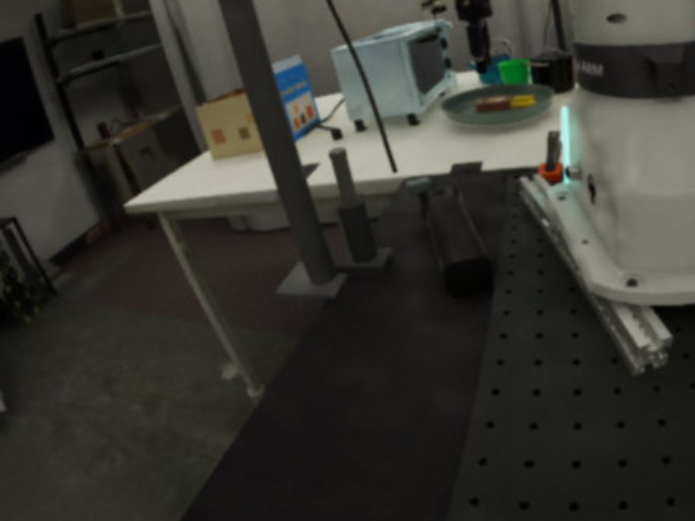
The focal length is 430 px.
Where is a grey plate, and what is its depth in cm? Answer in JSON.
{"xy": [468, 115], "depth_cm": 78.9}
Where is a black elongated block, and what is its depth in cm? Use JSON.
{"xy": [467, 254], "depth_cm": 34.6}
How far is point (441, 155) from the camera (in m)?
0.730
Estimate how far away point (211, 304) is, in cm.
111.6
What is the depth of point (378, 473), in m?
0.220
